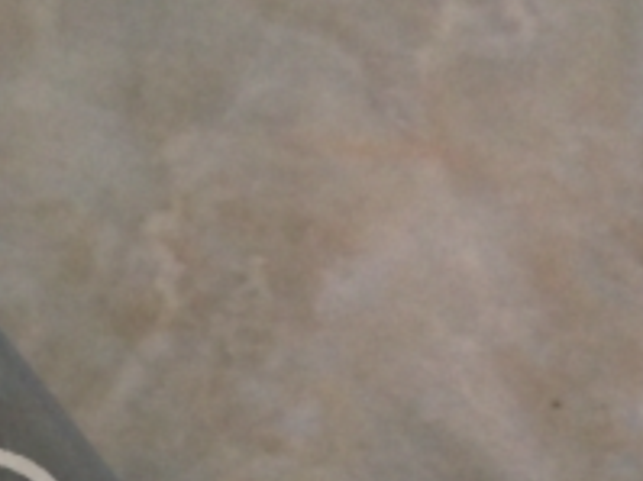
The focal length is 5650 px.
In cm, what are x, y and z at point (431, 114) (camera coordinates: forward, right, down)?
(151.2, 2.9, -3.4)

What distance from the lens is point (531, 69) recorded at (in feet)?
5.005

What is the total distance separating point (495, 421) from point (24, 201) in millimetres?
138

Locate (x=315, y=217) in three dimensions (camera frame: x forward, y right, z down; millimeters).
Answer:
(1487, -2, -6)

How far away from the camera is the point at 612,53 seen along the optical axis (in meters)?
1.532

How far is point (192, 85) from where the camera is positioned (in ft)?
4.957

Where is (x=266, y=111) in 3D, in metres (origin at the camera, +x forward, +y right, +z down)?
(1.508, -0.015, -0.034)

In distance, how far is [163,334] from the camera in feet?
4.785

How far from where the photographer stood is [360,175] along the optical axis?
149.7cm

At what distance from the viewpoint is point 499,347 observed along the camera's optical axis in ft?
4.810

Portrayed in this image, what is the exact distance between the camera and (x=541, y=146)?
1.509m

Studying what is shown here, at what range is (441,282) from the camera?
1477 millimetres

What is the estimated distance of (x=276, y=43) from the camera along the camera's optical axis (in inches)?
59.95
